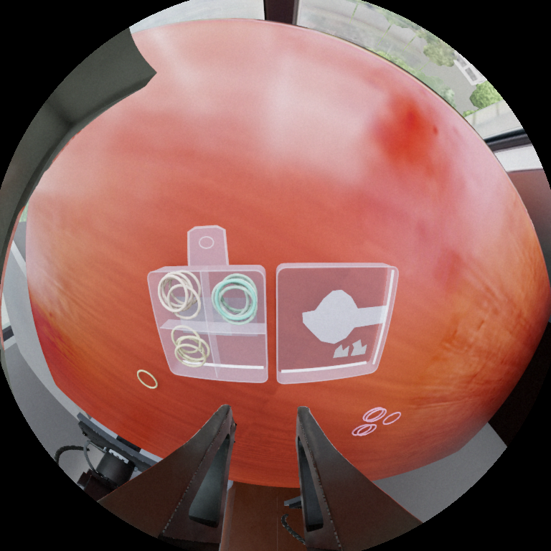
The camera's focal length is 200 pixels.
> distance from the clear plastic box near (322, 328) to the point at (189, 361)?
8.7 cm
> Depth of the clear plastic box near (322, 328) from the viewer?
10.7 cm
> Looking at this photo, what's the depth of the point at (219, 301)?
9.3 cm
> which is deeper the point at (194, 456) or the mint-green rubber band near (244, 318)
The mint-green rubber band near (244, 318)
